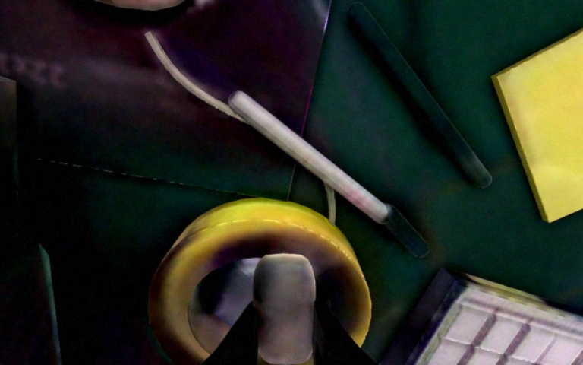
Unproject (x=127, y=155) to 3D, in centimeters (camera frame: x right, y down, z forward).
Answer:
(-6.9, -1.1, 11.8)

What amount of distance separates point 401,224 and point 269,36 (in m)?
0.09

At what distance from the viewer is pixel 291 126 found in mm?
115

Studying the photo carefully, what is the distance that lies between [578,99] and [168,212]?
0.584 ft

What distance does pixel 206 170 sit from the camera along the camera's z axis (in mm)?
120

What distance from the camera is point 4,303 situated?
0.349 feet

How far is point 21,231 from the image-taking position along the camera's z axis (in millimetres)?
133

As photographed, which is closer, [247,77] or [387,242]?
[247,77]

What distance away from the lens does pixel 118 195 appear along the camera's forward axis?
12.7cm

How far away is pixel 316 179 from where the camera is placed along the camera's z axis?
0.12 meters

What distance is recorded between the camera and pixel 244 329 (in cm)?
8.3

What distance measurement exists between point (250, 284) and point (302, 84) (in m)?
0.10

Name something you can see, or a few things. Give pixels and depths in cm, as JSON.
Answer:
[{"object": "dark pen", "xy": [428, 110], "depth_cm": 10.9}]

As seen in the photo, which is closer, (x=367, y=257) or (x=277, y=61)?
(x=277, y=61)

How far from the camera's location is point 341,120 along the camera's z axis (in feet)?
0.38

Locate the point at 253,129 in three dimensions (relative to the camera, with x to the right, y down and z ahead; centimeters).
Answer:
(-1.5, -2.2, 11.5)

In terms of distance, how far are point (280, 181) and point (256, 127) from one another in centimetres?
2.7
